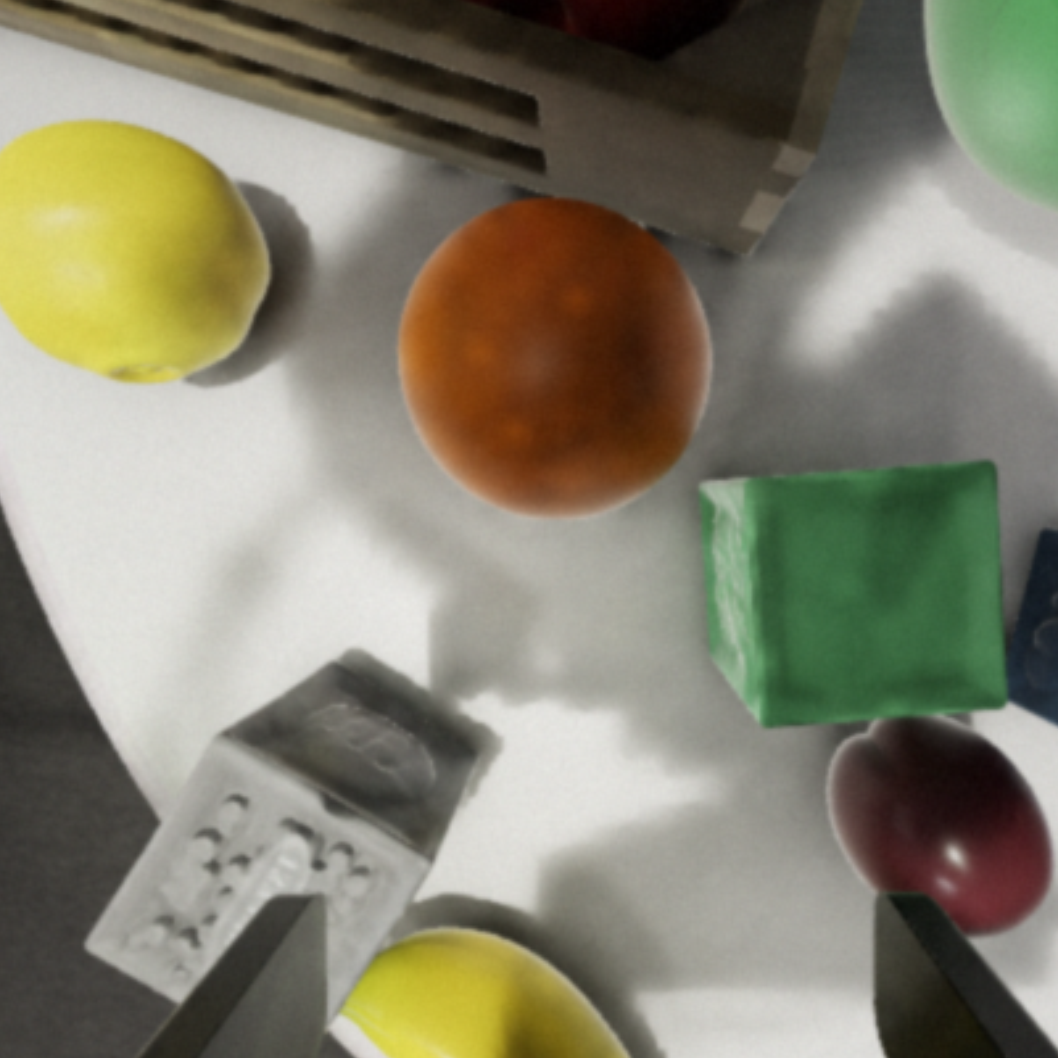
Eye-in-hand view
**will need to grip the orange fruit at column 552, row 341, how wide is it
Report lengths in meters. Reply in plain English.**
About 0.064m, judging by the image.

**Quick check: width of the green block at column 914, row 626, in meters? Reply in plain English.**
0.074m wide.

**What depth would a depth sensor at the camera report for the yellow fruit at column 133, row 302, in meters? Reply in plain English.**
I'd say 0.125m.

